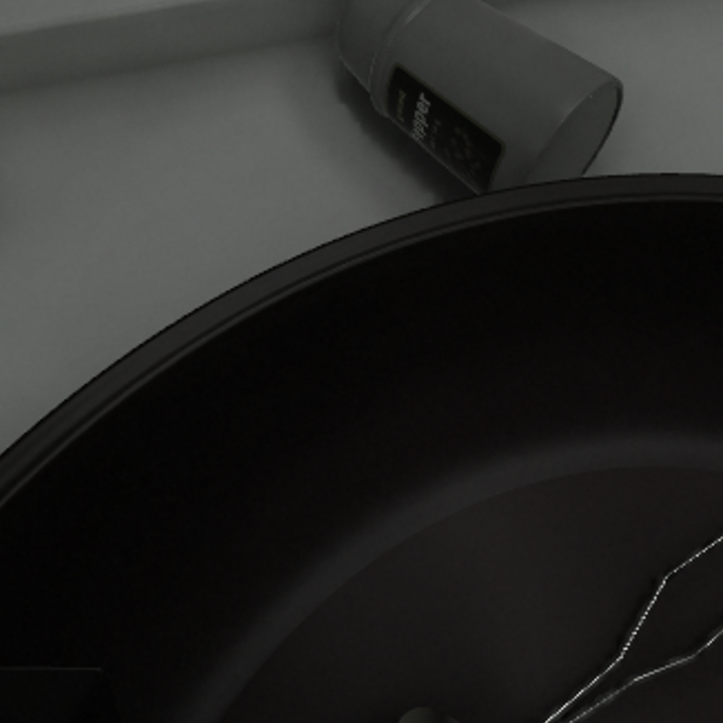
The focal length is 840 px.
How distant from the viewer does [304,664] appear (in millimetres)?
176

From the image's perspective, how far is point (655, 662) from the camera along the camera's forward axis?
174mm

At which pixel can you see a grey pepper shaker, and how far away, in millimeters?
(453, 98), 195 millimeters

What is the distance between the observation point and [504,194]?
0.509ft

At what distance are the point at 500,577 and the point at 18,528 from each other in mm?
95

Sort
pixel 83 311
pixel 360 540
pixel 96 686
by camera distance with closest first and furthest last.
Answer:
pixel 96 686 → pixel 360 540 → pixel 83 311

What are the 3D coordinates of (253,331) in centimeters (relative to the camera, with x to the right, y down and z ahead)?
(-1.8, -0.6, 14.8)

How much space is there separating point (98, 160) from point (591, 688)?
17.6 centimetres

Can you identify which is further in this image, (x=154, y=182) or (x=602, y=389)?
(x=154, y=182)

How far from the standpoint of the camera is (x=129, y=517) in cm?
15.6

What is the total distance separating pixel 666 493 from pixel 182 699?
0.110 meters

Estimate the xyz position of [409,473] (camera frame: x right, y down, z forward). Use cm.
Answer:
(1.1, 2.4, 18.7)

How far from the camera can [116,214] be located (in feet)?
0.730

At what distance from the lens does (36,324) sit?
21.1 centimetres

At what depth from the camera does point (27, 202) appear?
0.734 feet

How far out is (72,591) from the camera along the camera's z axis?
0.154 m

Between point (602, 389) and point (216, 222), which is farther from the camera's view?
point (216, 222)
